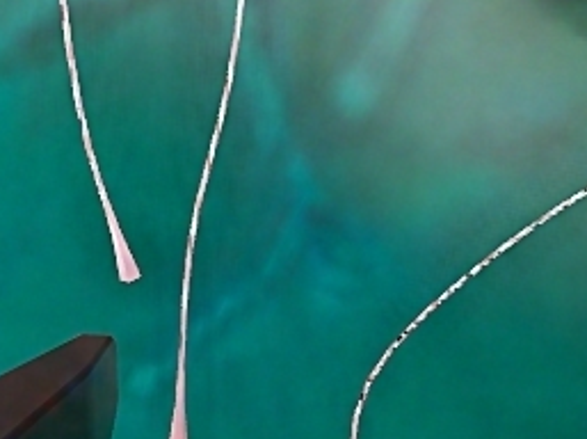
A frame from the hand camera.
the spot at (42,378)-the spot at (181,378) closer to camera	the spot at (42,378)
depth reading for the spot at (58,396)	8.5 cm
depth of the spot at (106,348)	10.2 cm
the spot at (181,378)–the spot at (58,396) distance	8.2 cm
